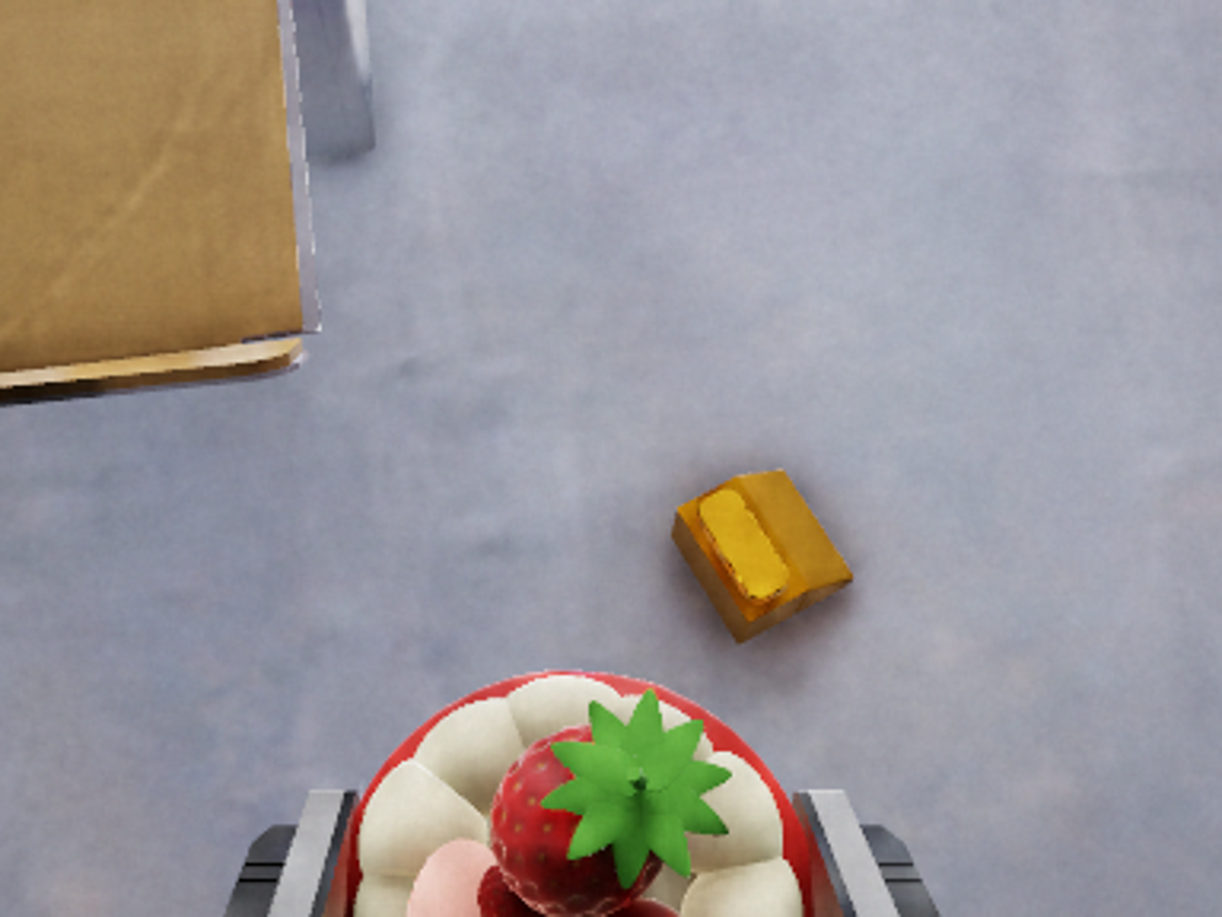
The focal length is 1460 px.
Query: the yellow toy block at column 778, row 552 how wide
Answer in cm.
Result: 3.3
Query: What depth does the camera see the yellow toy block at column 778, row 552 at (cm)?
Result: 33.1
